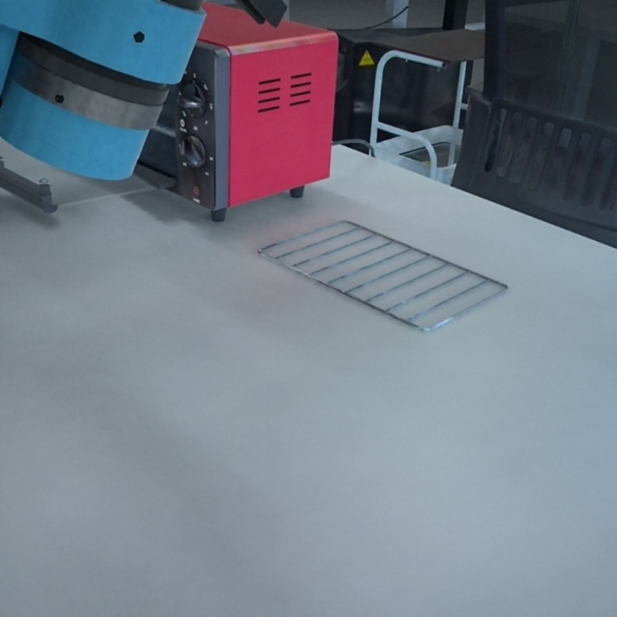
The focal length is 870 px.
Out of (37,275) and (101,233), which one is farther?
(101,233)

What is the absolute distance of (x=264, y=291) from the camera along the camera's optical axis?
0.847 meters

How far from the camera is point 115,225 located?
972 mm

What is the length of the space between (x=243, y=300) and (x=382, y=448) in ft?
0.821

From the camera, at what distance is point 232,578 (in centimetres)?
51.3

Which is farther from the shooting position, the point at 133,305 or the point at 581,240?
the point at 581,240

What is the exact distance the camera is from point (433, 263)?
0.928 m

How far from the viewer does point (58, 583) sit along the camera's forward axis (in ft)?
1.647

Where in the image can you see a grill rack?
(404, 321)

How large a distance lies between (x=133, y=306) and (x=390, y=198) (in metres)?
0.416

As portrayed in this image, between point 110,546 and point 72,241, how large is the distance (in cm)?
46.9

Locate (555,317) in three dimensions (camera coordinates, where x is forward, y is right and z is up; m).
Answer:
(0.831, 0.236, -0.009)

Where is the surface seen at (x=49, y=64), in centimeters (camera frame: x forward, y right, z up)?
(39.9, -11.9, 11.2)

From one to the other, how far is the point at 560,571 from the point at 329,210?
598 millimetres

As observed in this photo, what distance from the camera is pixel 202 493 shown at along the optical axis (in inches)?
22.79

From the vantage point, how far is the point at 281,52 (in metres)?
0.929

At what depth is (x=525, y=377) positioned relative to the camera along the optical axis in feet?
2.399

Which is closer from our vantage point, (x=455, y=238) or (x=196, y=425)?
(x=196, y=425)
